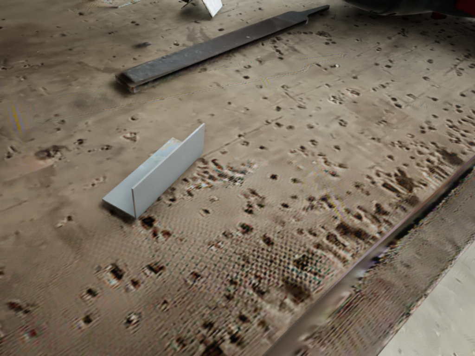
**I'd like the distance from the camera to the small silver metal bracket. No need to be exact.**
6 inches.

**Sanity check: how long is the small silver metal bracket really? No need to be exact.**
2 inches.

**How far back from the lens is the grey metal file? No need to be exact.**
10 inches.

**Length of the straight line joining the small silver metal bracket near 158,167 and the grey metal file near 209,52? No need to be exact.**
5 inches.

